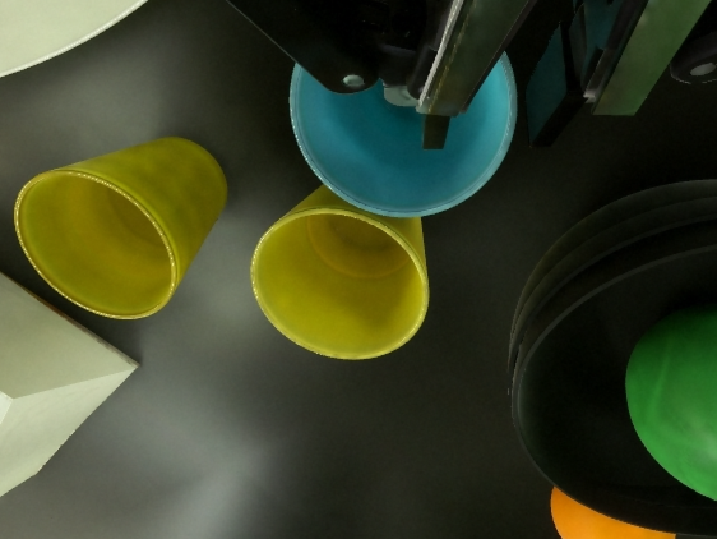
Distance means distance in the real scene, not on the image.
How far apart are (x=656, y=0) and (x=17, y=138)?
344 millimetres

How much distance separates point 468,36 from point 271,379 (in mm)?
328

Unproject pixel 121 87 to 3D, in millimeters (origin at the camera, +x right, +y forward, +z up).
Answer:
(-129, 273, 100)

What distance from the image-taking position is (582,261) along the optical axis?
19.2 centimetres

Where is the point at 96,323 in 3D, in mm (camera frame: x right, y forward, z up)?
(-196, 381, -40)

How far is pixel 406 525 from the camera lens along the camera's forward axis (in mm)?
443

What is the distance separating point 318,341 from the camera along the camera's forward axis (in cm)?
23.8

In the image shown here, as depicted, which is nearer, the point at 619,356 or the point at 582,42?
the point at 582,42

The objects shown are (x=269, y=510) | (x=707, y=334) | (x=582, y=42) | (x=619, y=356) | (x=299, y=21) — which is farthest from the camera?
(x=269, y=510)

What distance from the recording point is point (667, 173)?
0.786 ft

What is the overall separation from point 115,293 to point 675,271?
275 mm

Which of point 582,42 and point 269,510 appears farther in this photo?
point 269,510

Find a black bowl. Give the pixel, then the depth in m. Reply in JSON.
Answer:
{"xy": [573, 261], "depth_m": 0.198}

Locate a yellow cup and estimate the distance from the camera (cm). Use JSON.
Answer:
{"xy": [379, 296], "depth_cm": 25.8}

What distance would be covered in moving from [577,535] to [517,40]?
0.981 ft

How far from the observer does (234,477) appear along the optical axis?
45.5cm

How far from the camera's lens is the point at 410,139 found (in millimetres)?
232

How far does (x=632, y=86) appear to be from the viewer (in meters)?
0.101

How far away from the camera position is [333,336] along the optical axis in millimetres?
242
